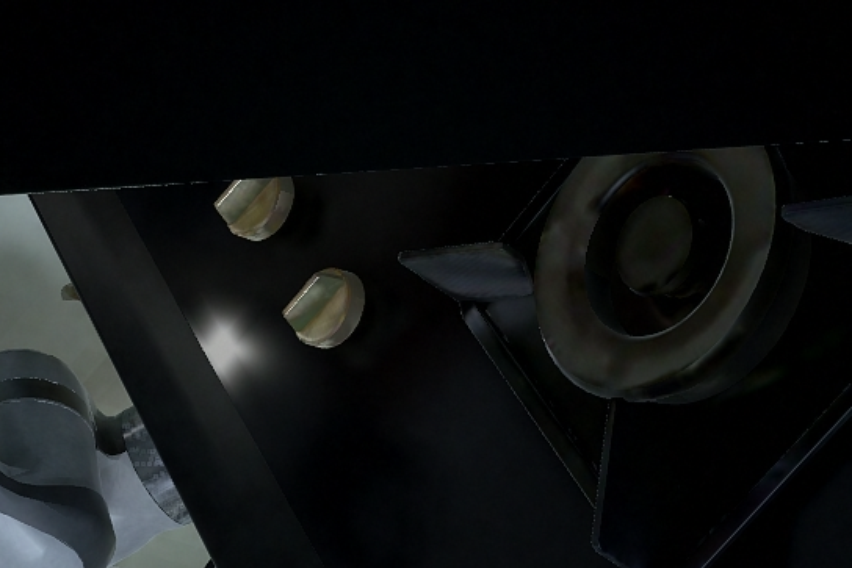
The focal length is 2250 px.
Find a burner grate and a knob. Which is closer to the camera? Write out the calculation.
Burner grate: pixel (627, 515), depth ~ 93.2 cm
Knob: pixel (334, 290), depth ~ 114.3 cm
Comparison: 93.2 < 114.3
Answer: burner grate
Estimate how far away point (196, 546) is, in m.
1.89
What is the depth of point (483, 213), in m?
1.11
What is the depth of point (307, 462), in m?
1.15
